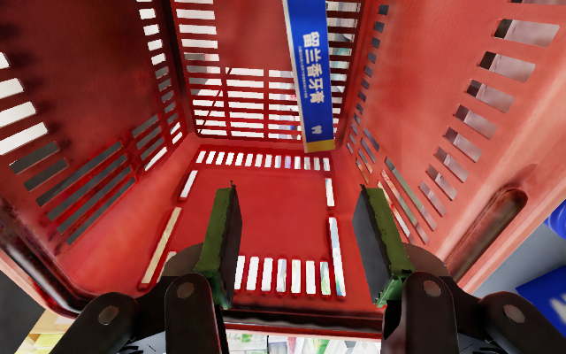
> Report the distance the spot at (19,48) lies ahead of the fingertips along the gripper's heading. Use centimeters. A rough figure will do. Return JSON.
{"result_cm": 8}
> From fingertips to the red plastic basket at (87,90), what's the distance? Use centimeters. A rough figure will do. Return JSON.
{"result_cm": 20}
> Find the distance between the toothpaste box at (312,88) and the camera. Use centimeters. A rough figure will do. Return JSON.
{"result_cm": 28}
> Where is the spot at (488,20) left-right relative to the gripper fingers, and how far? Use centimeters. A rough figure will do. Return JSON. Count right as positive.
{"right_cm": 10}
> How far to the left or right of where the gripper is pointing is the toothpaste box at (312,88)? Use centimeters. A rough figure will do. Return JSON. Count right as positive.
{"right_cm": 3}
> What lateral offset separates the spot at (19,48) from the gripper's fingertips? Use centimeters. A rough figure will do. Return JSON. Use signs: + is right.
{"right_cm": -17}
> Does the spot at (331,150) lie on the left-hand or right-hand side of the gripper? Return JSON.
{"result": "right"}
